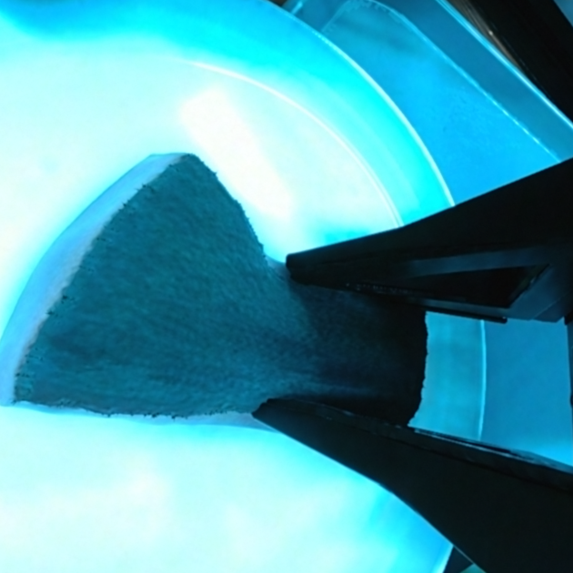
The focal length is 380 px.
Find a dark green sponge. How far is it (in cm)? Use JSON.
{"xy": [165, 245], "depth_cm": 6.8}
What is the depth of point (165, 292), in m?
0.07
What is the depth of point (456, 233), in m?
0.07
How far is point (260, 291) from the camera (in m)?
0.08
